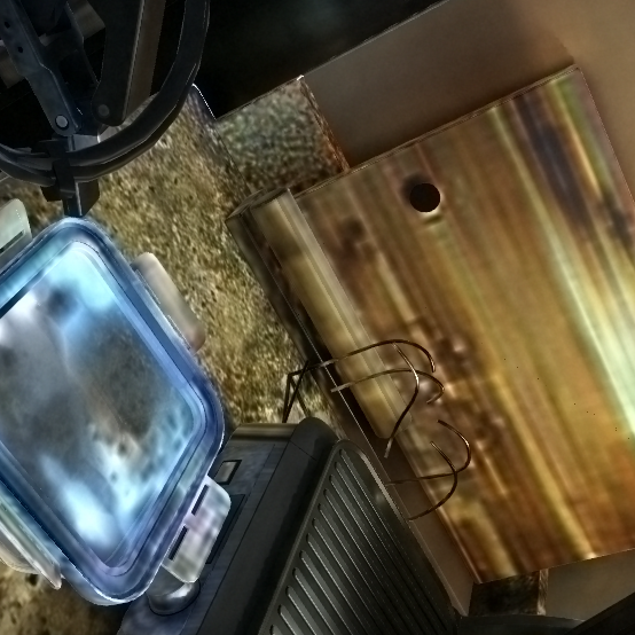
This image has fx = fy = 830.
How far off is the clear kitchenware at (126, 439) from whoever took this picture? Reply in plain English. Relative to the camera, the clear kitchenware at (126, 439) sits at a depth of 18.5 inches.
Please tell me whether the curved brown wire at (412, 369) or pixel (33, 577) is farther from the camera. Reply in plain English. In this photo, of the curved brown wire at (412, 369) and pixel (33, 577), the more distant one is the curved brown wire at (412, 369).
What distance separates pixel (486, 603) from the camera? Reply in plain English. The camera is separated from pixel (486, 603) by 36.3 inches.
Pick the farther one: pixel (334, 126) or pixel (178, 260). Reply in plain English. Measured from the camera, the farther of pixel (334, 126) and pixel (178, 260) is pixel (334, 126).
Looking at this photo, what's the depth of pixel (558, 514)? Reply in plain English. The range from the camera to pixel (558, 514) is 34.8 inches.
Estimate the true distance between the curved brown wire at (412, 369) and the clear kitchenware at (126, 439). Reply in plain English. A string stretched from the curved brown wire at (412, 369) to the clear kitchenware at (126, 439) would measure 12.0 inches.
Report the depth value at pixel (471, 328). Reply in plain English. From the lens, pixel (471, 328) is about 31.9 inches away.
